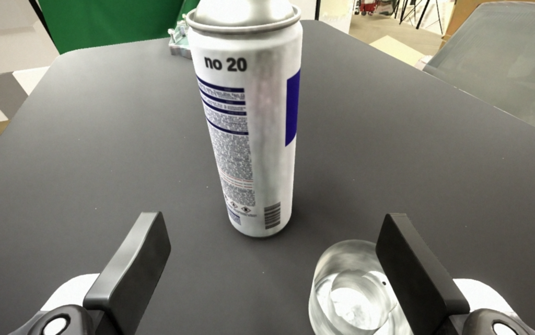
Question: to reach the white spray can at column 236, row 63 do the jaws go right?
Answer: no

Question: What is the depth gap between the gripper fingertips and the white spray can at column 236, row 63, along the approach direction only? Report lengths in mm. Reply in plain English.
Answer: Only counting the approach direction, the white spray can at column 236, row 63 is forward of the fingertip plane by 34 millimetres.

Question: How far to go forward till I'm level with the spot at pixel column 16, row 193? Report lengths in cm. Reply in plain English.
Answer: Along where the gripper points, the separation between its tips and the spot at pixel column 16, row 193 is 13.1 centimetres.

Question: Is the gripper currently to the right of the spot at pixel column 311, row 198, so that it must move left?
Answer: no

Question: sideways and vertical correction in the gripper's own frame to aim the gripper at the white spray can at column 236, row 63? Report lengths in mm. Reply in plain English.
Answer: To line the gripper up with the white spray can at column 236, row 63 in its own frame, it should move 15 millimetres left and 56 millimetres up.

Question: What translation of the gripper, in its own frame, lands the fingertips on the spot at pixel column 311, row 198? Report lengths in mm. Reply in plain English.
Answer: The fingertips will meet the spot at pixel column 311, row 198 after a gripper-frame move of 43 millimetres right, 83 millimetres down and 115 millimetres forward.

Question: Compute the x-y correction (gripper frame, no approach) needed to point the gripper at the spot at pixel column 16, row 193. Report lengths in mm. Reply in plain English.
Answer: To center the spot at pixel column 16, row 193 on the tool axis, the gripper moves 272 millimetres left and 88 millimetres down.

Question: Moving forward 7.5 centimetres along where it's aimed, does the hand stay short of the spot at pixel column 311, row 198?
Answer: yes

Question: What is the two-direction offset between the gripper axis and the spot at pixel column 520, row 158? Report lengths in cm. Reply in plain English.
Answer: To line the gripper up with the spot at pixel column 520, row 158 in its own frame, it should move 28.9 centimetres right and 6.3 centimetres down.

